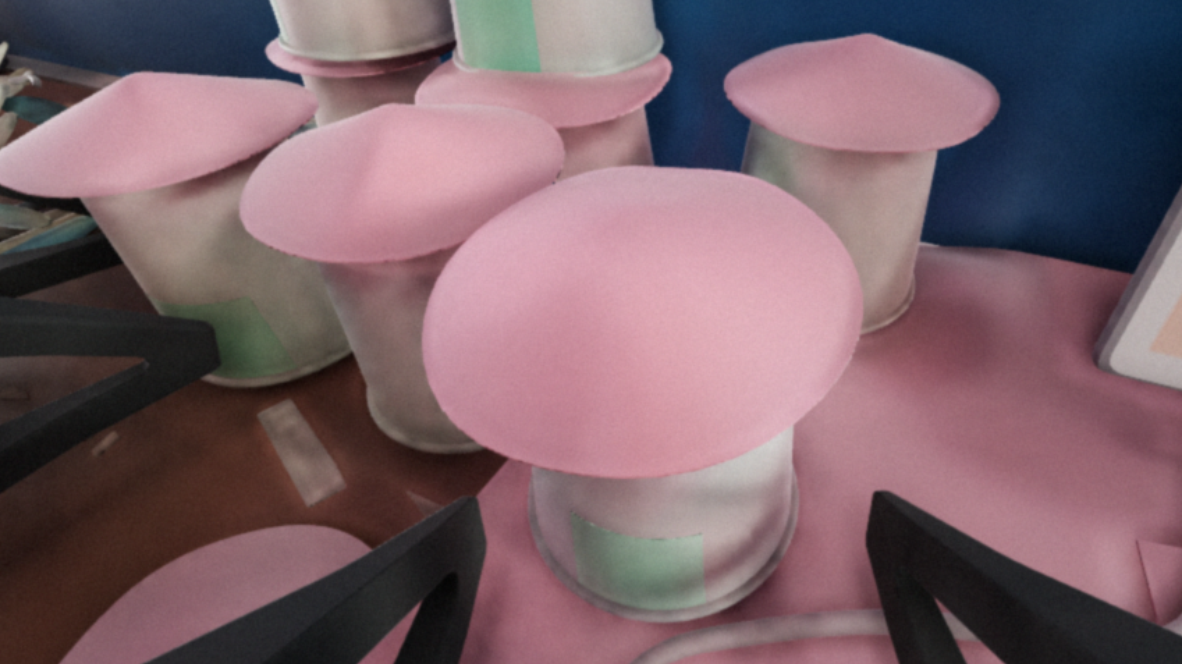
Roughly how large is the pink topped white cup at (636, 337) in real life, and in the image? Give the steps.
Real size ≈ 9.7 cm
Edge pixels: (557, 579), (693, 168)
Size in pixels = √((693 − 557)² + (579 − 168)²) = 433 px
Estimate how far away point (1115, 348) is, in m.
0.166
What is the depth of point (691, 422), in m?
0.073
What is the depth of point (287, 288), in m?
0.169
